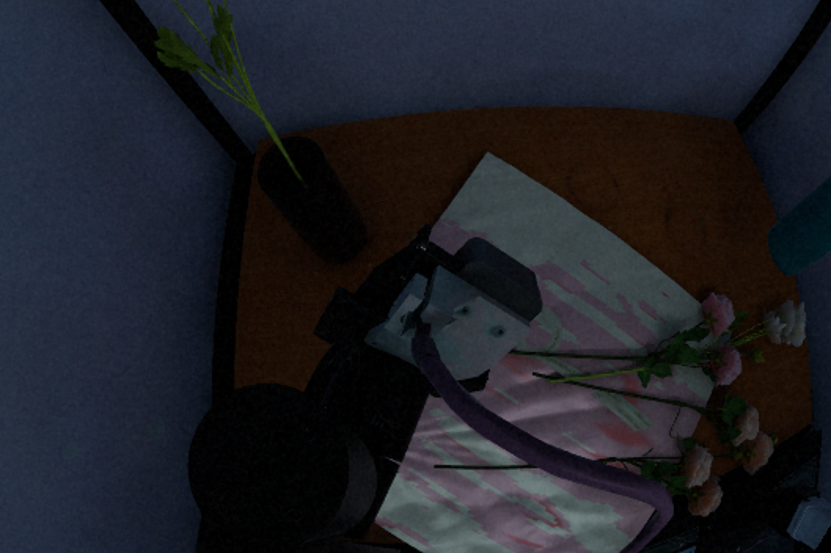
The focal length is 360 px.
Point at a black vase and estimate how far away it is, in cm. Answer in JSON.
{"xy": [316, 225], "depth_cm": 41.5}
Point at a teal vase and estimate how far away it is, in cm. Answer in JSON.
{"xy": [783, 234], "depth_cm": 26.8}
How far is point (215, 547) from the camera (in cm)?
7.8
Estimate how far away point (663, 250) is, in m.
0.460
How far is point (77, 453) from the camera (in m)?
0.264
